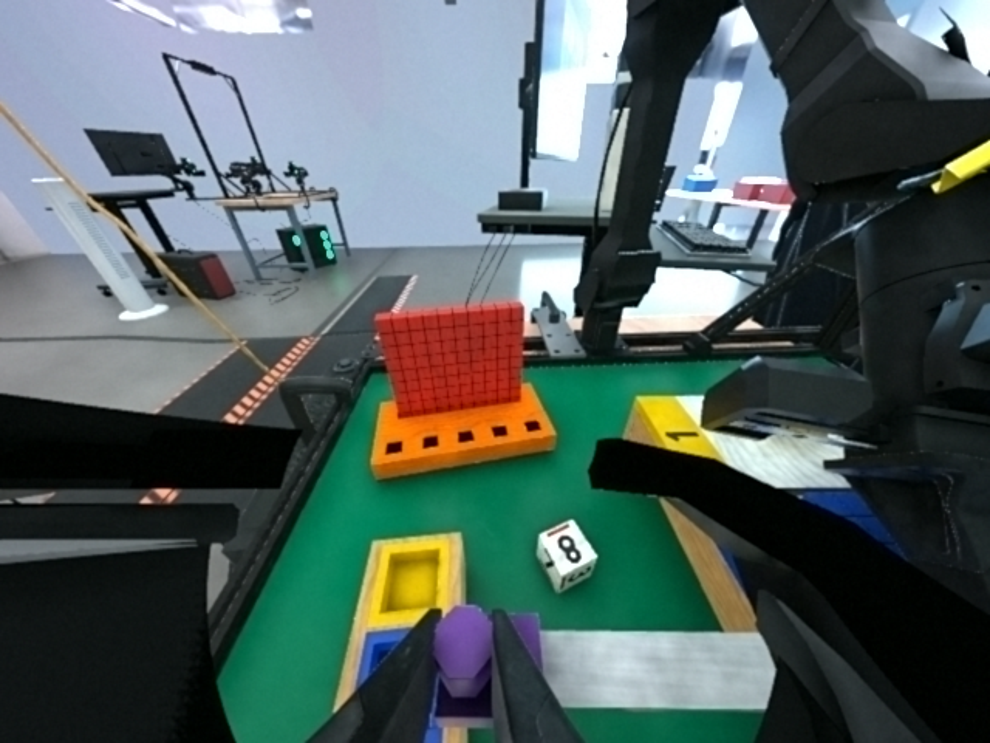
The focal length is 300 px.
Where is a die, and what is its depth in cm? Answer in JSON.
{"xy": [559, 559], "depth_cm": 21.3}
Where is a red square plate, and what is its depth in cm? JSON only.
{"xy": [483, 350], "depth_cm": 31.2}
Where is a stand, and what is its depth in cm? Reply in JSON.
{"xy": [512, 437], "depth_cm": 31.2}
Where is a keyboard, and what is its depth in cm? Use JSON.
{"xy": [686, 242], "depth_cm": 87.6}
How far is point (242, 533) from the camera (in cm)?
56.3
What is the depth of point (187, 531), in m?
0.01
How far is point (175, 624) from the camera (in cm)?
1.1
